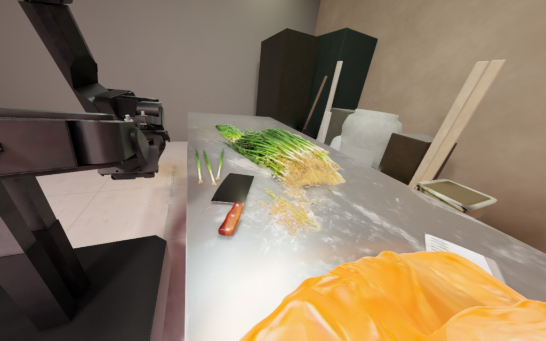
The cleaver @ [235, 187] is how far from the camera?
52.5 centimeters.
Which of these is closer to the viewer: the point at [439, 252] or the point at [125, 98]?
The point at [439, 252].
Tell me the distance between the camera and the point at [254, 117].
175.1 centimeters.
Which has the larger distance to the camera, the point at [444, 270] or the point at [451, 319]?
The point at [444, 270].
